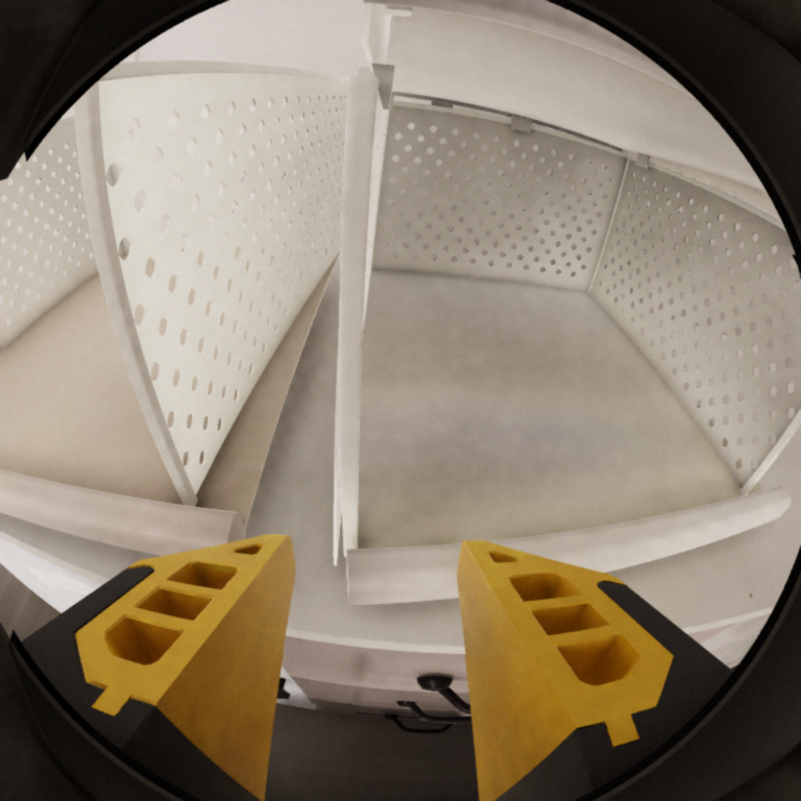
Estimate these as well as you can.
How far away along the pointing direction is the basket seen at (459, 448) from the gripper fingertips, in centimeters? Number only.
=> 15.2
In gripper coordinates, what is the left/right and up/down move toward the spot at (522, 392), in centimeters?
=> 10.7 to the right and 5.1 down
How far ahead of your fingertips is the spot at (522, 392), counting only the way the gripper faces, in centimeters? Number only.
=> 22.0
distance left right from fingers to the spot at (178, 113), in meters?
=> 0.079 to the left
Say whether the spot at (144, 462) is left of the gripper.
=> yep
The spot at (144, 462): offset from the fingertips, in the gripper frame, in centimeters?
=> 14.1 to the left, 4.4 down and 10.4 forward
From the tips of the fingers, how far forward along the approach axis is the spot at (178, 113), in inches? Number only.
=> 3.2
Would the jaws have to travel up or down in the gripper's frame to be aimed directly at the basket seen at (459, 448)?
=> down
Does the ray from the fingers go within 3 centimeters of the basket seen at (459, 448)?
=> nope
